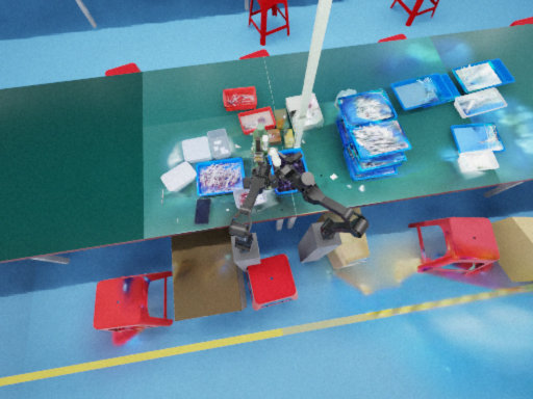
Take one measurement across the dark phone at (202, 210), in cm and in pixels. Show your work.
True span: about 15.0 cm
Opposite edges: (201, 224), (203, 198)
Span in pixels = sqrt((203 - 201)^2 + (224 - 198)^2) = 26 px
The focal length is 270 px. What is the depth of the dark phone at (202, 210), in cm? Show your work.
Distance = focal length * true span / span in pixels = 270 * 15.0 / 26 = 155.8 cm
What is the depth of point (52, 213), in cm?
152.8
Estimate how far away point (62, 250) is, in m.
1.458
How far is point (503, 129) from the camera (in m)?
1.712
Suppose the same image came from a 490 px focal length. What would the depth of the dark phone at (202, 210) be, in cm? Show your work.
Distance = focal length * true span / span in pixels = 490 * 15.0 / 26 = 282.7 cm
